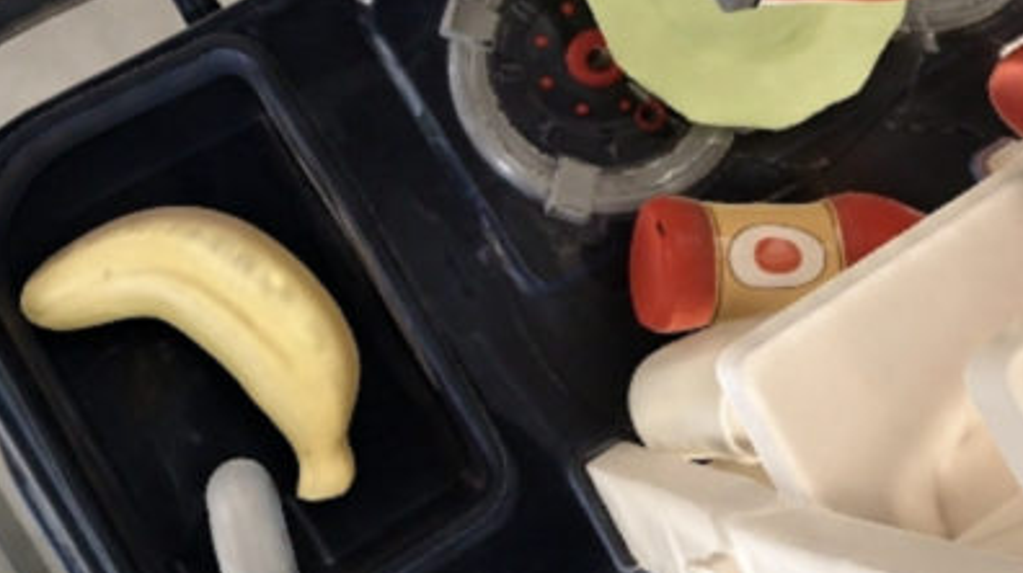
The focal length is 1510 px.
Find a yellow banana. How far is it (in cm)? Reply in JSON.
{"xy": [259, 341], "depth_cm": 37.5}
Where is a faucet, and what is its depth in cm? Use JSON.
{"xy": [262, 540], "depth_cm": 33.8}
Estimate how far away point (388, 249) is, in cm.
39.1
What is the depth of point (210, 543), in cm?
39.4
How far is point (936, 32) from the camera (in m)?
0.44
